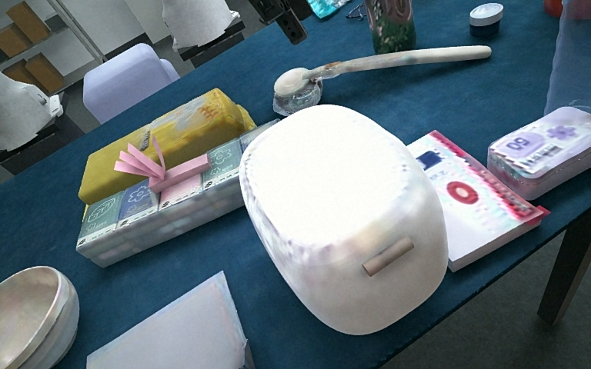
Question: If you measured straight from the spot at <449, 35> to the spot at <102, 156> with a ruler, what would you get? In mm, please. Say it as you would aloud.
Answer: Five hundred forty-five millimetres

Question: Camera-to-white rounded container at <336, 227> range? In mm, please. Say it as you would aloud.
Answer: One hundred ninety-one millimetres

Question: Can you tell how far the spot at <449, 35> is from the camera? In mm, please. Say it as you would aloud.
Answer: Five hundred one millimetres

